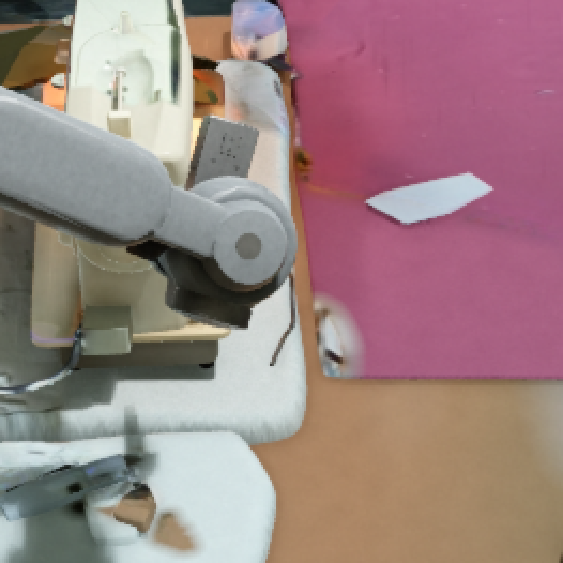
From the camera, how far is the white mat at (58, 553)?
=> around 2.10 m
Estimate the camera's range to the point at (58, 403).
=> around 2.21 m
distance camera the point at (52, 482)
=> around 2.15 m
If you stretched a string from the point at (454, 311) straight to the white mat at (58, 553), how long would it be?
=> around 0.46 m
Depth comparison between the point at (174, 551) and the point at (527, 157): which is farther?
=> the point at (527, 157)
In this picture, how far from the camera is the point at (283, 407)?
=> around 2.22 m
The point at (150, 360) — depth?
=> around 2.23 m
